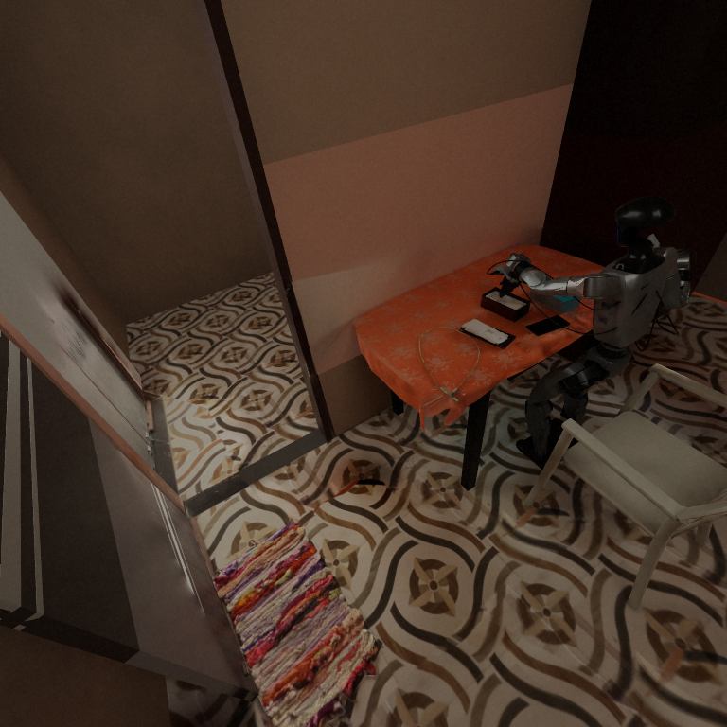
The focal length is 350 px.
distance between the open phone box at (512, 312) and the multicoloured rag mat at (289, 601):
1.54 m
range to the spot at (682, 476):
1.24 m
farther of the spot at (5, 551) and the white phone packaging at (474, 323):
the white phone packaging at (474, 323)
Distance (the spot at (459, 0), the white phone packaging at (474, 323)):
1.12 m
measured depth of the white plastic chair at (650, 476):
1.26 m
